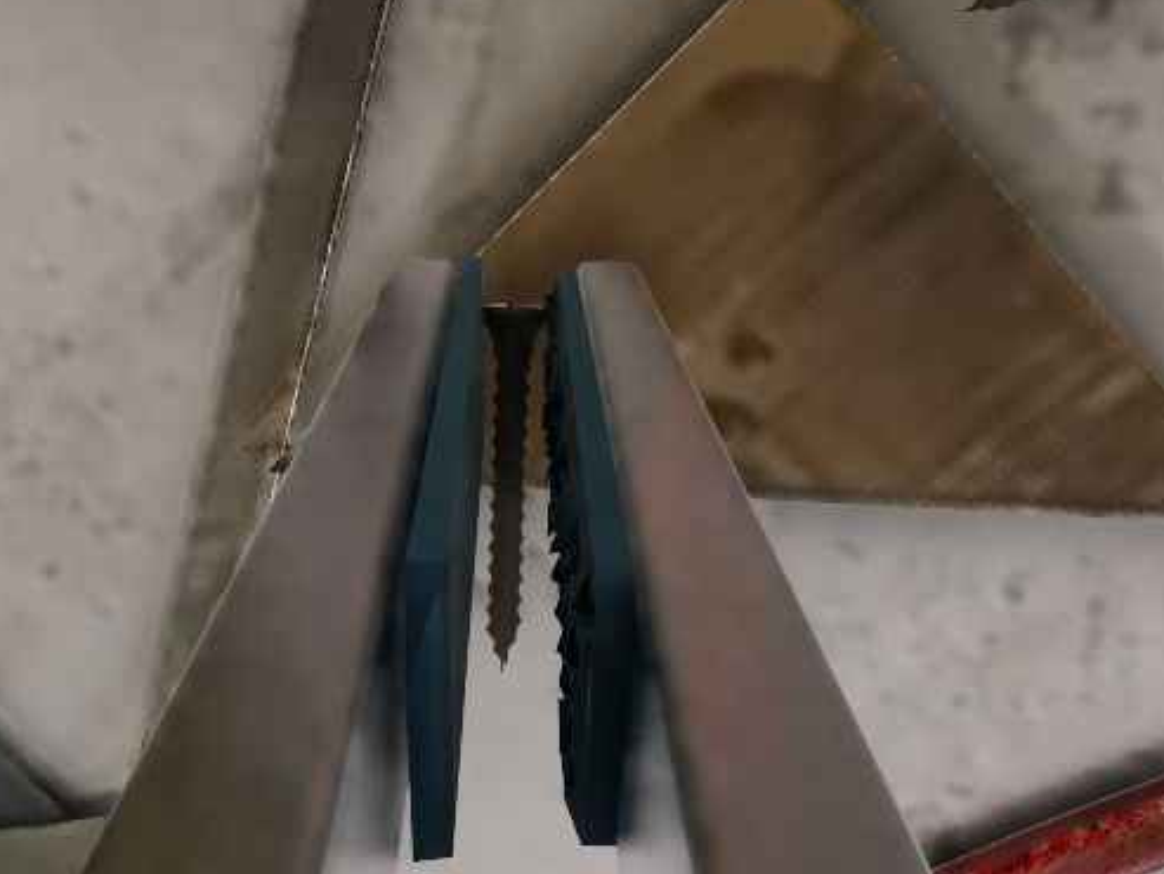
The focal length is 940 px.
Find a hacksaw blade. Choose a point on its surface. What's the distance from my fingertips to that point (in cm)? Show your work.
Where the fingertips would meet: at (514, 351), depth ≈ 9.7 cm
Hacksaw blade: at (324, 138), depth ≈ 13.6 cm
Ahead = object depth - fingertip depth = 13.6 - 9.7 = 3.9 cm
Right of the fingertips ≈ -2.7 cm
Down from the fingertips ≈ -3.2 cm
Distance = √(ahead² + right² + down²) = √(3.9² + (-2.7)² + (-3.2)²) = 5.7 cm
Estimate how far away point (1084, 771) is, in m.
0.155
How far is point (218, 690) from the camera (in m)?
0.037
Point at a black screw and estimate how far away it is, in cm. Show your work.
Pixel: (511, 426)
Edge pixels: (514, 304), (514, 642)
Size in pixels = 642 - 304 = 338 px
True size ≈ 3.5 cm
Depth = focal length × true size / size in pixels = 940 × 3.5 / 338 = 9.7 cm
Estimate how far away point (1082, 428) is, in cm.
12.3
